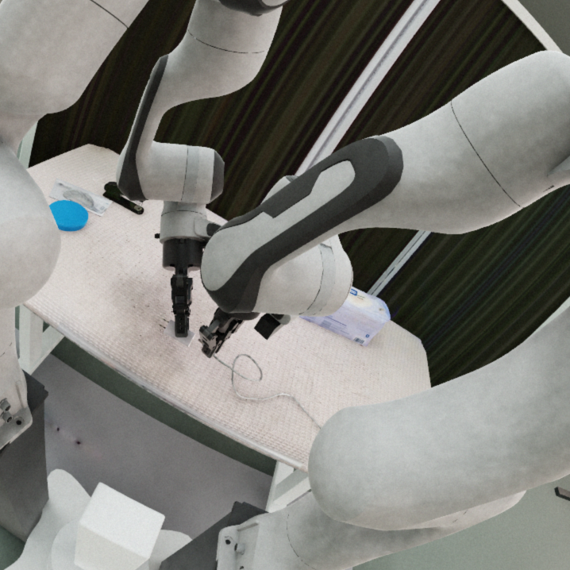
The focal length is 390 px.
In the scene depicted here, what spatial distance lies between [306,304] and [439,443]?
226mm

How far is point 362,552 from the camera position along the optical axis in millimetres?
333

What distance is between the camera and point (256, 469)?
4.625ft

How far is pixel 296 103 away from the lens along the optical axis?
968 mm

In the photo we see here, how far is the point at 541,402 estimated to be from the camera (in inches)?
7.96

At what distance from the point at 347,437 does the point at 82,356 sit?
1.41 meters

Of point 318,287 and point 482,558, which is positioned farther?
point 482,558

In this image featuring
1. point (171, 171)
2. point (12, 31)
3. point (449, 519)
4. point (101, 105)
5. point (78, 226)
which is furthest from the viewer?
point (101, 105)

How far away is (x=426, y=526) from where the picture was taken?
0.27 m

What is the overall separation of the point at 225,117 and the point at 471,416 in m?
1.03

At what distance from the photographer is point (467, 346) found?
1243mm

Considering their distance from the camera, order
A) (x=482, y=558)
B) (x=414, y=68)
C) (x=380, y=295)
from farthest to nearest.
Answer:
(x=482, y=558)
(x=380, y=295)
(x=414, y=68)

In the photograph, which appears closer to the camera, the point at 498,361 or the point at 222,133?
the point at 498,361

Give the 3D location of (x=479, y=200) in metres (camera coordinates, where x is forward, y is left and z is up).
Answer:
(0.265, -0.146, 0.065)

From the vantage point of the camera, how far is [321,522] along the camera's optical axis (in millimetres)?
358

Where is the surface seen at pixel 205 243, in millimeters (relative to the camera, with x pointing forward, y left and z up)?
(702, 145, 75)

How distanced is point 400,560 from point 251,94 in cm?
182.6

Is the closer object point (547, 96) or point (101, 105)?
point (547, 96)

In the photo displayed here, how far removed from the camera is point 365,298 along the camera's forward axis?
1004mm

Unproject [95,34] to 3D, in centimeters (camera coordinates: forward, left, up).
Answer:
(22.7, 14.4, 18.3)

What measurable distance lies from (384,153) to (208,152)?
1.326ft

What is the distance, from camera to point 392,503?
0.24 meters

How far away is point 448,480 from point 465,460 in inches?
0.74
